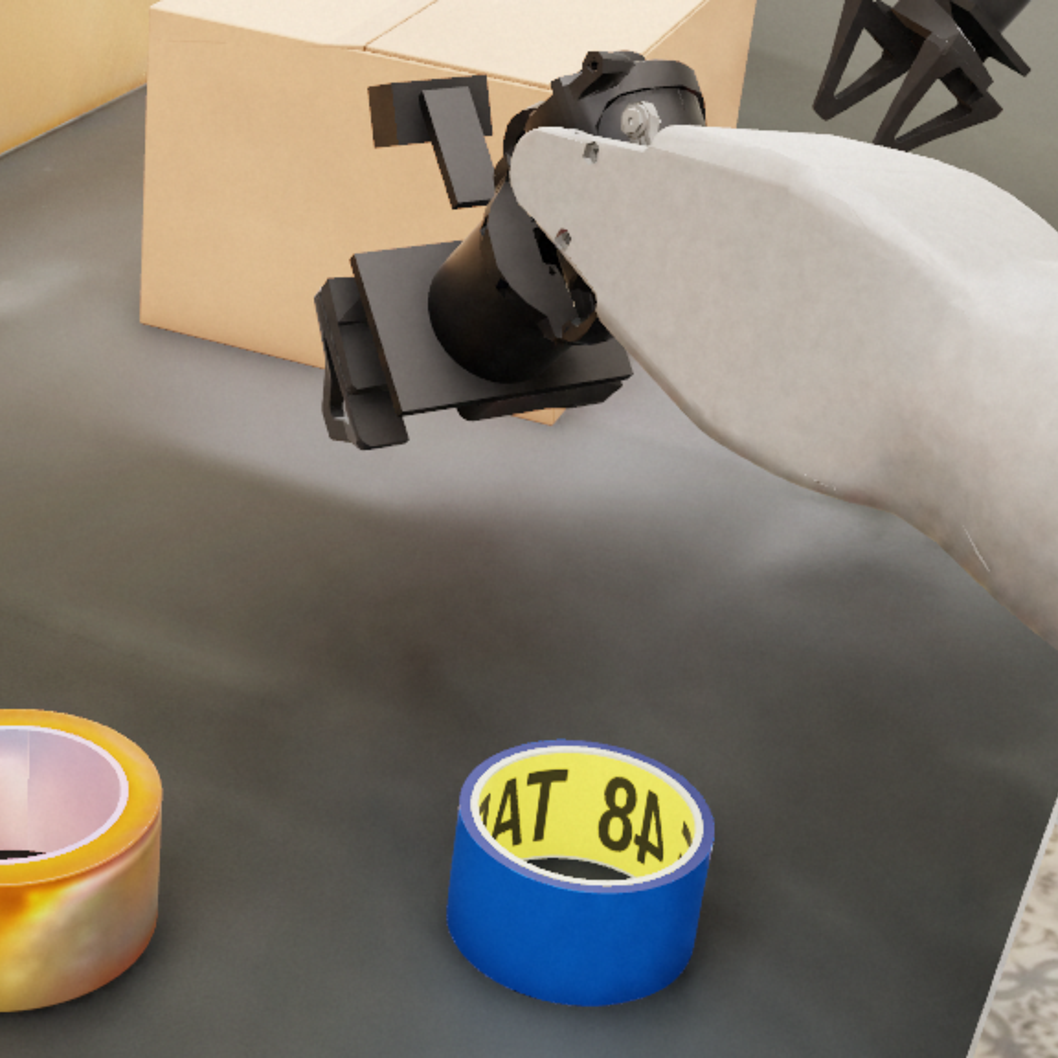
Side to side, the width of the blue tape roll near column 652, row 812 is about 8.7 cm.
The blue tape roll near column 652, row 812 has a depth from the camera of 81.9 cm.
